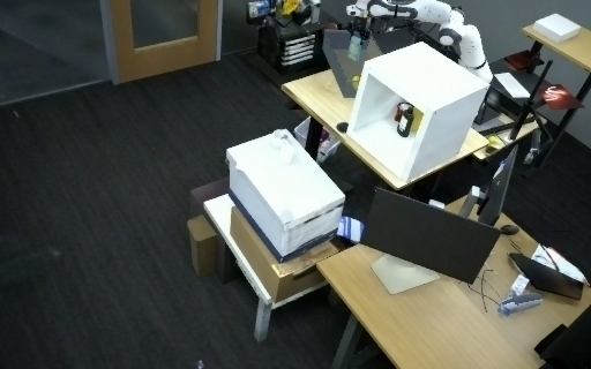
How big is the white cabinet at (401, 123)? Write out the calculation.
Physical span ~ 56.7 cm
Edge pixels: (378, 160), (444, 56)
Apparent span = sqrt((444 - 378)**2 + (160 - 56)**2) = 123 px
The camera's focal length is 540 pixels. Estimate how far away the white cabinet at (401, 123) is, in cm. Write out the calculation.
Distance = focal length * physical span / apparent span = 540 * 56.7 / 123 = 248.9 cm
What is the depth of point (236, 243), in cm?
282.3
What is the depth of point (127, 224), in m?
3.404
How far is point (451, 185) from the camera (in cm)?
375.2
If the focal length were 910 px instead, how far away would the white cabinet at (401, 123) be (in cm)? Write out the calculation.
Distance = focal length * physical span / apparent span = 910 * 56.7 / 123 = 419.5 cm
